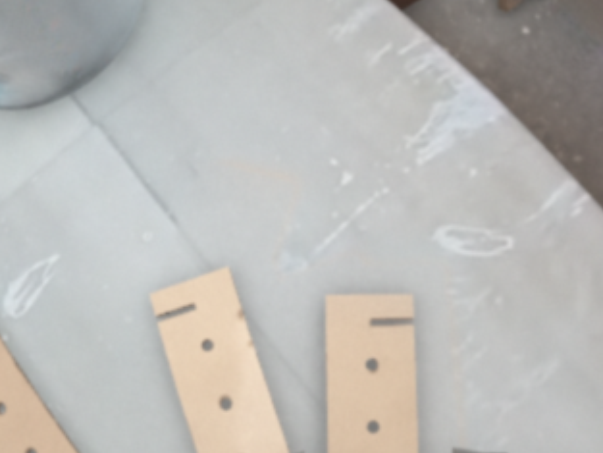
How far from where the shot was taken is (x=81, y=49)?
293 mm

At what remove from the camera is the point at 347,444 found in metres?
0.251

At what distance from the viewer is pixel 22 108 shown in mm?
309

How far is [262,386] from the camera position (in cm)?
26.2

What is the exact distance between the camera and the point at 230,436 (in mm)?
257

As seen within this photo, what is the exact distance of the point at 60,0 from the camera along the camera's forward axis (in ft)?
0.857

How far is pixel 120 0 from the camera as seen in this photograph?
11.78 inches
